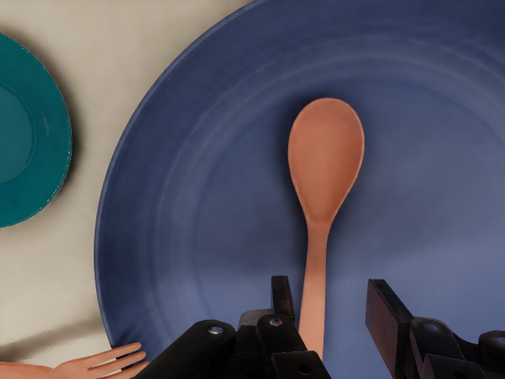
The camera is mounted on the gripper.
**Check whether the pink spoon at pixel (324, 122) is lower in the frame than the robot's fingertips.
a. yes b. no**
b.

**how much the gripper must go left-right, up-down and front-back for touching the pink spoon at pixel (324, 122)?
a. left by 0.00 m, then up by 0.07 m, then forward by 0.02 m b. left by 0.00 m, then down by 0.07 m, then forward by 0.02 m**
a.

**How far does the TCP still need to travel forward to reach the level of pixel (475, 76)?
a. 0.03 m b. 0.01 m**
a.

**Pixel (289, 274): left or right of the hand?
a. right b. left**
b.

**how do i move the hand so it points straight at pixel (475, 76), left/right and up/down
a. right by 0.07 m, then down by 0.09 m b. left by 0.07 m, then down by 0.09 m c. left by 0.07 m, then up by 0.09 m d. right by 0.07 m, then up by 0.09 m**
d.

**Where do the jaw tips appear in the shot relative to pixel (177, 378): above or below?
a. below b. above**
b.

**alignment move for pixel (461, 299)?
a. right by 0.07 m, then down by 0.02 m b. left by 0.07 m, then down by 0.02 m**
a.

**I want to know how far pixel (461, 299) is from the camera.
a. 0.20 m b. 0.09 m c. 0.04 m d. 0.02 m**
a.

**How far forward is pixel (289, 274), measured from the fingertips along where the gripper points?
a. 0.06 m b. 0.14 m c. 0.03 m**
c.

